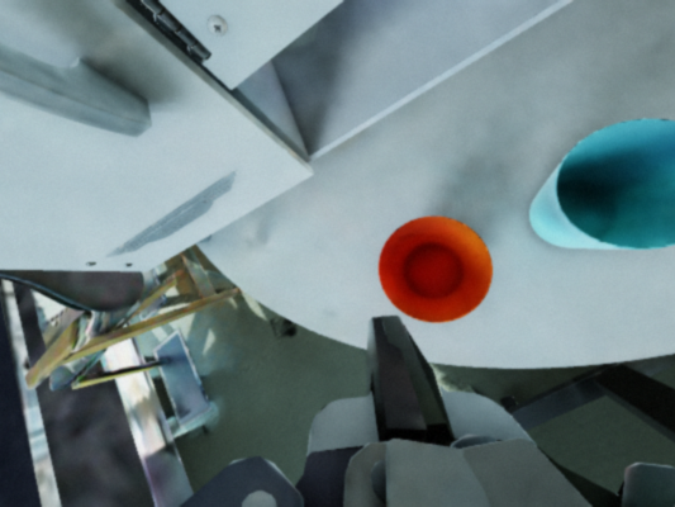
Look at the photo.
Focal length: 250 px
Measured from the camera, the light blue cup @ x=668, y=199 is 168 millimeters away.
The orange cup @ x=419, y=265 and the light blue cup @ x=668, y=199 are 169 millimeters apart.
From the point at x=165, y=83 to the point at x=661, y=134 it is 279 millimeters.
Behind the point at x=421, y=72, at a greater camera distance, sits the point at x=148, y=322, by 717 millimeters.
